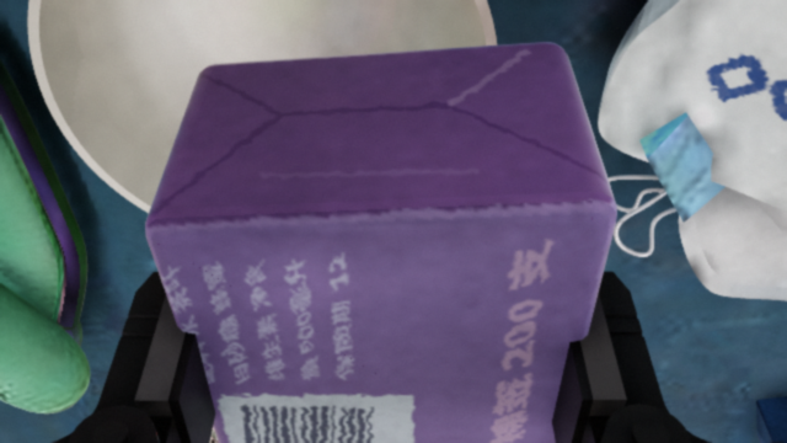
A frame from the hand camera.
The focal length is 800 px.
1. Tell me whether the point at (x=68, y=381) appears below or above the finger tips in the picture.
The point at (x=68, y=381) appears below the finger tips in the picture.
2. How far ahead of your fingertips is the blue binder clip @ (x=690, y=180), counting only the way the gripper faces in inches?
3.6 in from the fingertips.
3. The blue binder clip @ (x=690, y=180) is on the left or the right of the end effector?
Right, that's it.
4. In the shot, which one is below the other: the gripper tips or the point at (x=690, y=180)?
In the shot, the gripper tips are below the point at (x=690, y=180).
